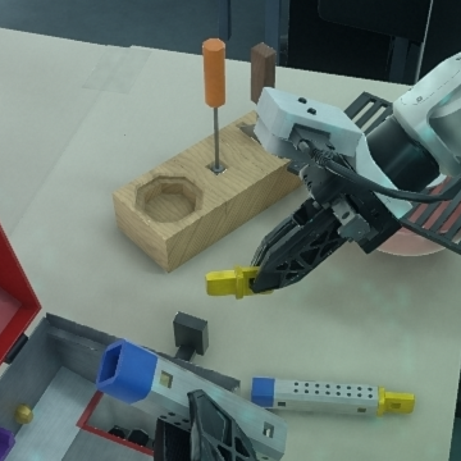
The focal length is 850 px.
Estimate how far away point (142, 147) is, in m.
0.815
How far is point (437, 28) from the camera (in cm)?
163.2
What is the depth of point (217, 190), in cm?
71.4
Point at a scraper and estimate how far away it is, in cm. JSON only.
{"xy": [260, 56], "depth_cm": 68.0}
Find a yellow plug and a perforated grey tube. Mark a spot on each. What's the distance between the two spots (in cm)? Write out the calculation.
Yellow plug: at (219, 281), depth ≈ 54.8 cm
Perforated grey tube: at (299, 398), depth ≈ 60.5 cm
Offset across the image ≈ 10.3 cm
Depth offset = 60.5 - 54.8 = 5.7 cm
Distance = sqrt(offset across the image^2 + depth offset^2) = sqrt(10.3^2 + 5.7^2) = 11.8 cm
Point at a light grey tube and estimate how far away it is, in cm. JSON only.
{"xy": [133, 383], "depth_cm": 33.5}
